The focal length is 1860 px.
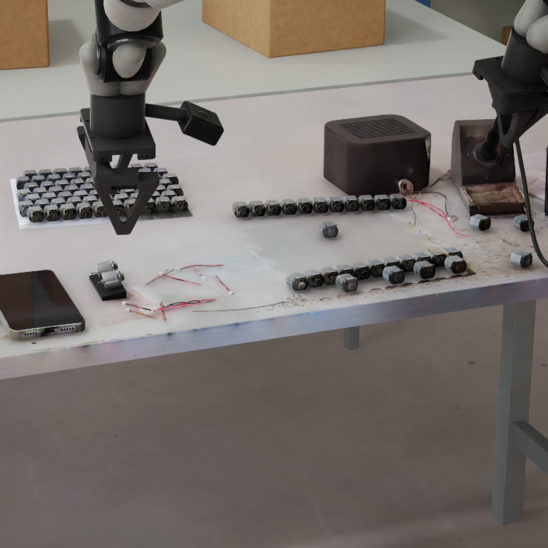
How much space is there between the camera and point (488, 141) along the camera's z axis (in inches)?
90.35

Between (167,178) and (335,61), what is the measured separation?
2.230 ft

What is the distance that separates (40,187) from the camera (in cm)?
235.5

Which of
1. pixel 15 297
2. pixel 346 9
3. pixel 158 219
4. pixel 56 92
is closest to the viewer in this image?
pixel 15 297

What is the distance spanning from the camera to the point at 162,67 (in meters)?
2.935

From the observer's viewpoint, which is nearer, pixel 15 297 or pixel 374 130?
pixel 15 297

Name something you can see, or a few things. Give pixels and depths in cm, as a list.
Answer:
- black phone [47,315]: 196.0 cm
- small motor [421,267]: 209.1 cm

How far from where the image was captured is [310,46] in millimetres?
3014

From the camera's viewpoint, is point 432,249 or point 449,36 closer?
point 432,249

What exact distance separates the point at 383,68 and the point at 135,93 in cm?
109.5

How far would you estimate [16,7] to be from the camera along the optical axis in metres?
2.879

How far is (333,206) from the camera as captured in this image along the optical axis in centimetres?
229.7

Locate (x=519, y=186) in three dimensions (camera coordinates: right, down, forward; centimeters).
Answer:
(31.6, -11.3, 239.8)

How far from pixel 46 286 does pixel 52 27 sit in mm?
1221

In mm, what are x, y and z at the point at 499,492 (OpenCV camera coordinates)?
(381, 369, 3143)

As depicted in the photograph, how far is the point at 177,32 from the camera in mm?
3146

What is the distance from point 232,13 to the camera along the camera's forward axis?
3089mm

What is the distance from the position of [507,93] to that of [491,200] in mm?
348
